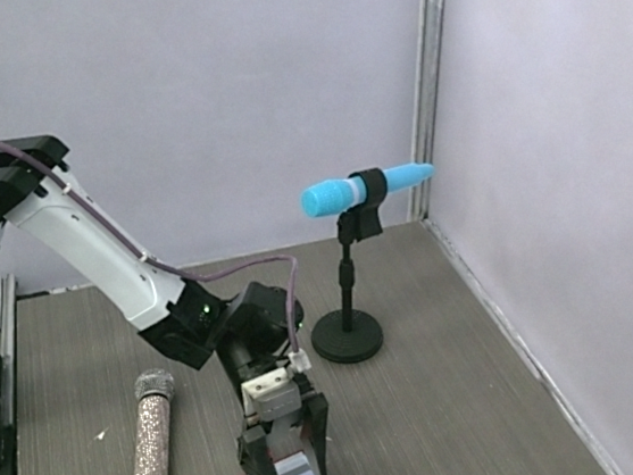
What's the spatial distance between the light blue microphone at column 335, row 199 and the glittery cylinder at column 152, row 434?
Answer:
About 374 millimetres
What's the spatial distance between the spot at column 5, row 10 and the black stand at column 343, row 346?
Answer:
About 649 millimetres
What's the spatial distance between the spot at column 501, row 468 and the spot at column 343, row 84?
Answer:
About 687 millimetres
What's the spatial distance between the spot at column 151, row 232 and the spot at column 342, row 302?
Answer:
About 419 millimetres
